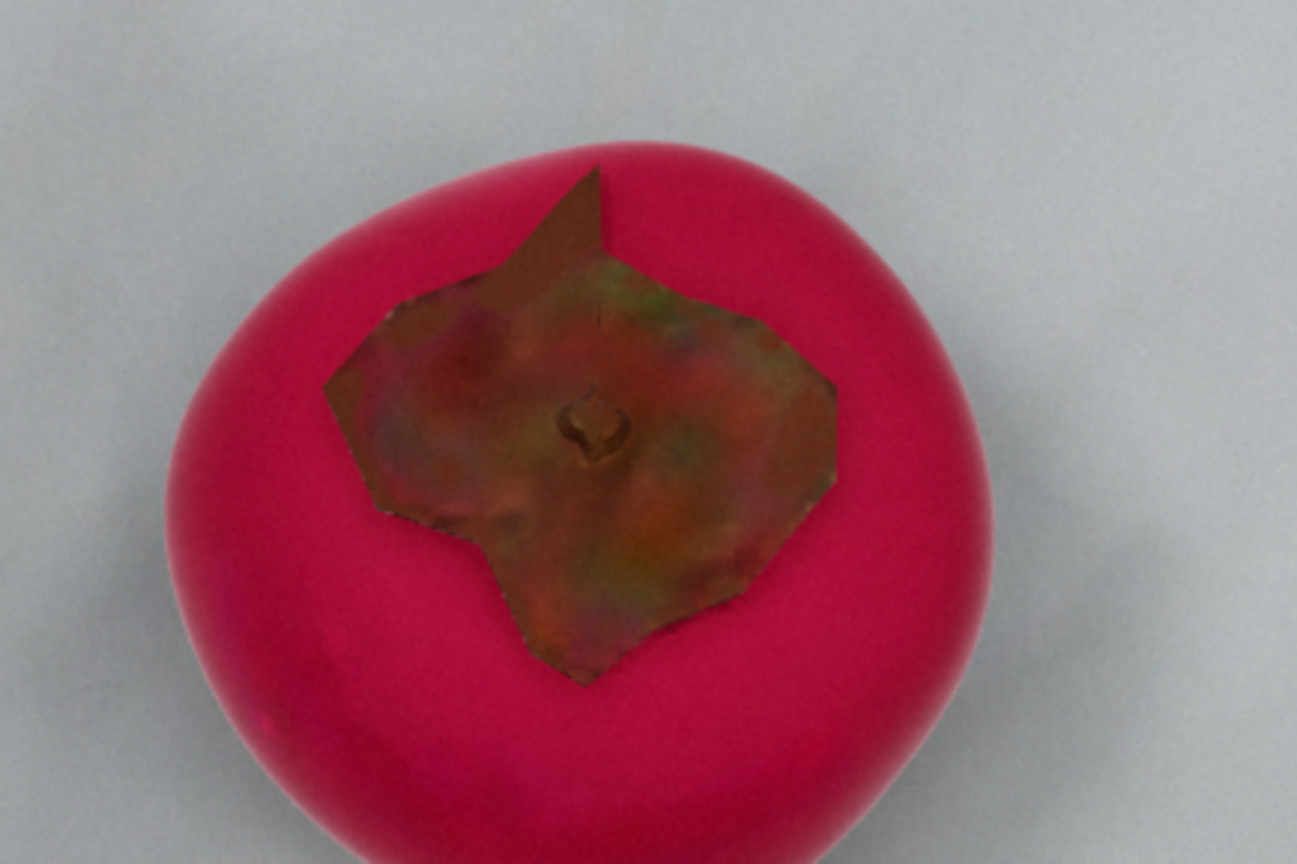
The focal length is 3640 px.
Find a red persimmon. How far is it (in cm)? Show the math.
Position in the image: (539, 429)
Edges: (165, 502), (995, 502)
Span in pixels = 995 - 165 = 830 px
Real span ≈ 8.3 cm
Distance from the camera = focal length × real span / span in pixels = 3640 × 8.3 / 830 = 36.4 cm
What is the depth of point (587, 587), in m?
0.35
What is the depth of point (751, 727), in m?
0.35
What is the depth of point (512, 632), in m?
0.35
